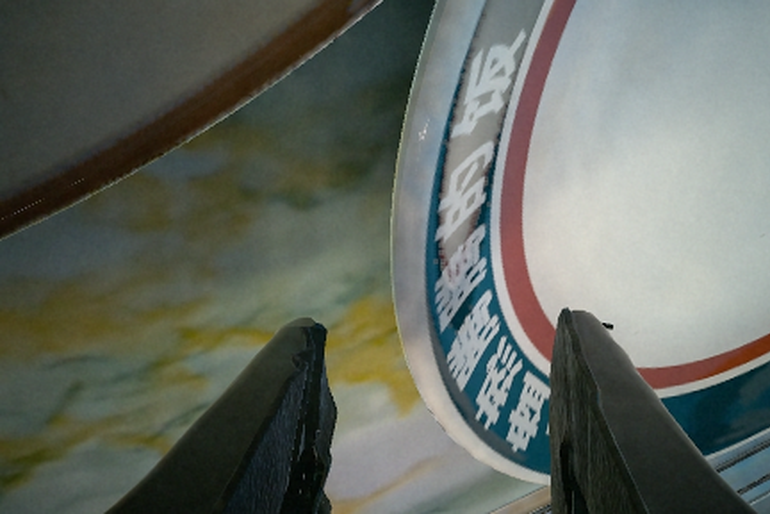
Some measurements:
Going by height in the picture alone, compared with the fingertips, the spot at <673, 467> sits lower.
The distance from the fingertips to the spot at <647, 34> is 2 inches.
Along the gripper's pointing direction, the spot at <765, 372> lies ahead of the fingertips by 2 inches.
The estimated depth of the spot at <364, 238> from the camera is 4 inches.
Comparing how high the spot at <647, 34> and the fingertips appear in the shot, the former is higher.
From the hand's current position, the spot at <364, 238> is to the left.
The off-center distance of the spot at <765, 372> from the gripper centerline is 3 inches to the right.
